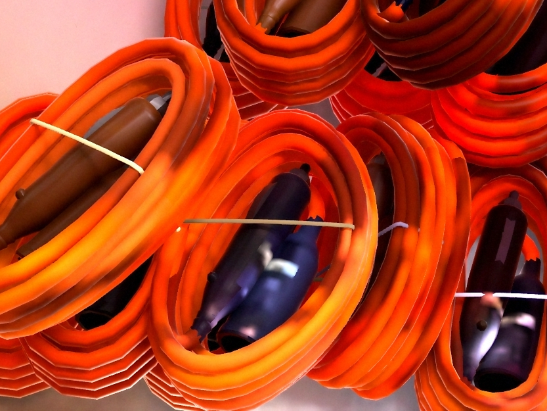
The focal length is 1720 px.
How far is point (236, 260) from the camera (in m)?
0.736
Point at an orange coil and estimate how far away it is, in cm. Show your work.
Location: (222, 269)
Edge pixels: (182, 395), (349, 142)
Size in the image = √((349 − 182)² + (395 − 142)²) = 303 px
Real size ≈ 13.5 cm
Distance = focal length × real size / size in the image = 1720 × 13.5 / 303 = 76.6 cm
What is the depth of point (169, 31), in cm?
86.8
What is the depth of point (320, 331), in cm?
71.3
